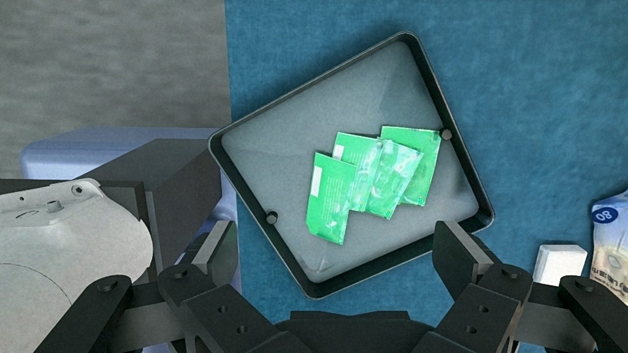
need distance the green sachet at 335,176 to the black tray at 356,91
Answer:
~11.0 cm.
need distance the surface at 190,84 to the surface at 92,220
Answer:
~81.8 cm.
need distance the surface at 145,87 to the surface at 584,10
Answer:
~114.7 cm.
need distance the surface at 84,42 to the surface at 476,296
Answer:
~135.8 cm.
